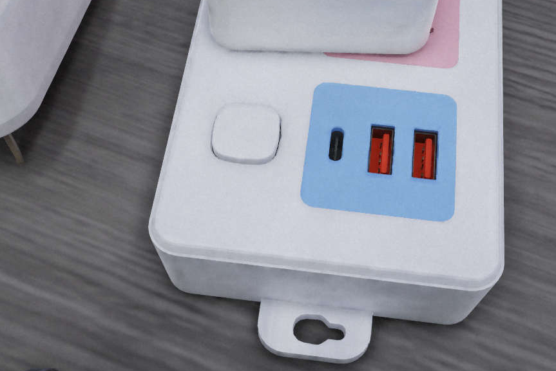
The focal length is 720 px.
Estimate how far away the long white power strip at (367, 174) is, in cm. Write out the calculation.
True span ≈ 7.7 cm
Edge pixels: (159, 174), (503, 174)
Apparent span = 503 - 159 = 344 px
Depth = focal length * true span / apparent span = 720 * 7.7 / 344 = 16.1 cm
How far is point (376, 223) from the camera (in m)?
0.158
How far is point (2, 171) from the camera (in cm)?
19.8
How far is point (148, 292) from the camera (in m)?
0.183
